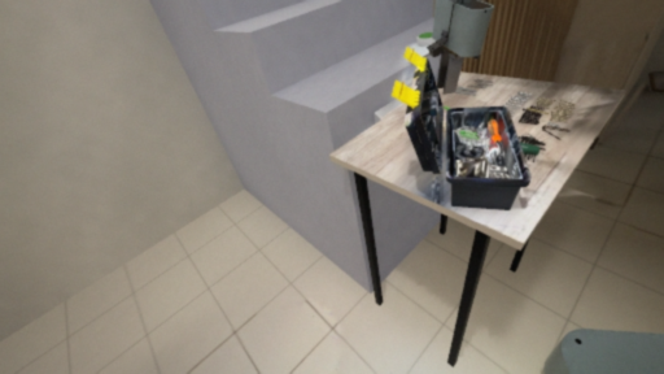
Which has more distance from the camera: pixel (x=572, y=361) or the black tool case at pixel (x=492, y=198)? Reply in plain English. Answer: Measured from the camera, the farther of the black tool case at pixel (x=492, y=198) and pixel (x=572, y=361) is pixel (x=572, y=361).
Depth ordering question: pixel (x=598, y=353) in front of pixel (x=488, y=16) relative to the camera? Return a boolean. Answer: False
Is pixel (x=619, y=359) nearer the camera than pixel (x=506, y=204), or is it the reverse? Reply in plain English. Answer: Between pixel (x=619, y=359) and pixel (x=506, y=204), the lens is nearest to pixel (x=506, y=204).
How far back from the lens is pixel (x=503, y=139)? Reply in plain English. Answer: The camera is separated from pixel (x=503, y=139) by 53.5 cm.
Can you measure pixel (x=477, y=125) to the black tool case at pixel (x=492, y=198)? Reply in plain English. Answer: The distance from pixel (x=477, y=125) to the black tool case at pixel (x=492, y=198) is 22.4 cm.
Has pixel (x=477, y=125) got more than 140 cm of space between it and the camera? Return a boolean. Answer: False
